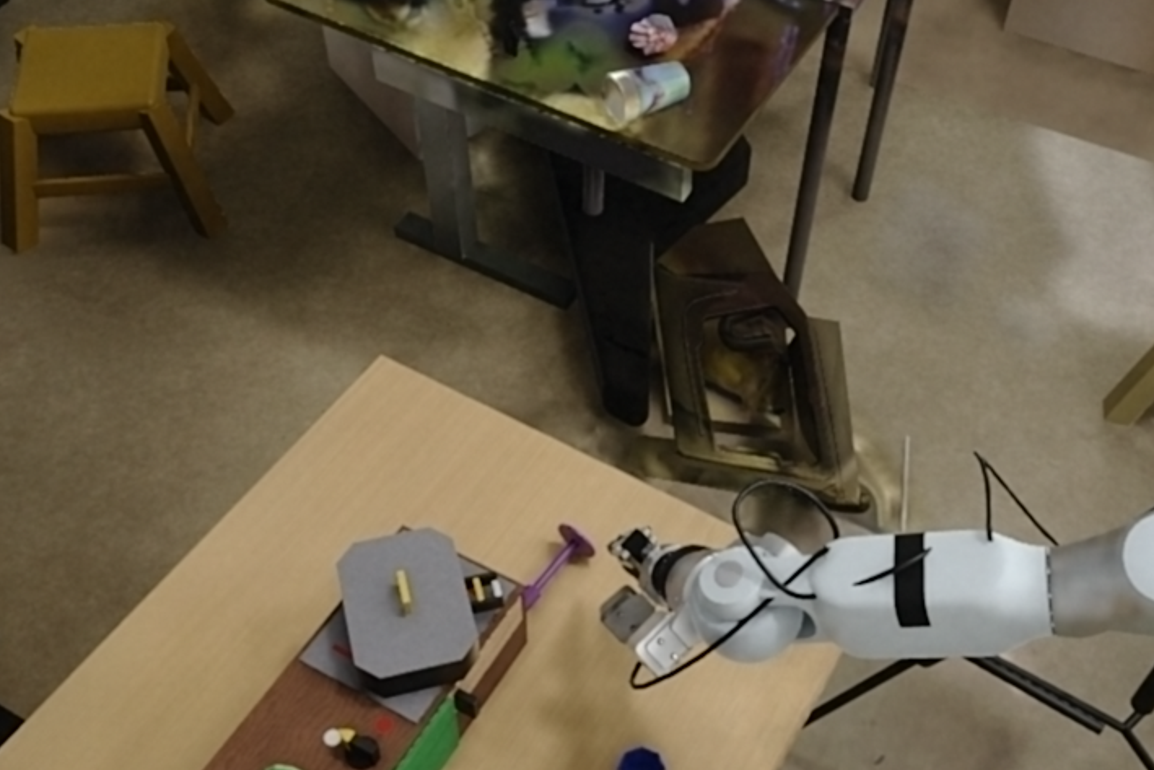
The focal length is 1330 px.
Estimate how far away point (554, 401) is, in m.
2.618
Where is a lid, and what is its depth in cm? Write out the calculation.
Position in the image: (388, 622)
Edge pixels: (345, 615), (465, 588)
Apparent size = sqrt((465 - 345)^2 + (615 - 588)^2) = 123 px
True size: about 11.6 cm
Depth = focal length * true size / apparent size = 1330 * 11.6 / 123 = 125.4 cm
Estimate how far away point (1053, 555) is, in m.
1.029
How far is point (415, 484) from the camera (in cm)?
156.3
